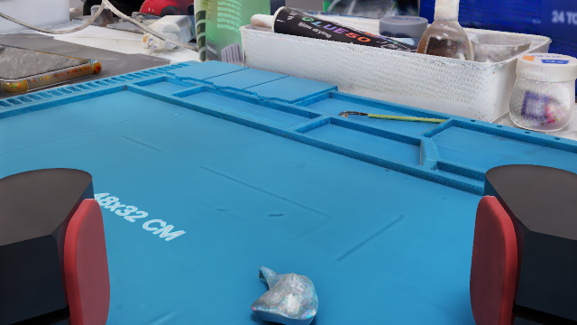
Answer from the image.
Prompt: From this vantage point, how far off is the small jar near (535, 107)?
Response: 0.337 m or so.

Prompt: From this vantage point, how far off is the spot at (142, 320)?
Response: 0.180 m or so.

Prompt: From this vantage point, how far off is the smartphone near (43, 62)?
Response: 0.471 m or so.

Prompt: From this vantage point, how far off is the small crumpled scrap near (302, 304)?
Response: 0.176 m or so.

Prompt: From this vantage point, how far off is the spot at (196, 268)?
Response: 0.206 m or so.

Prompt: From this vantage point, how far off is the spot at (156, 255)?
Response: 0.215 m or so.

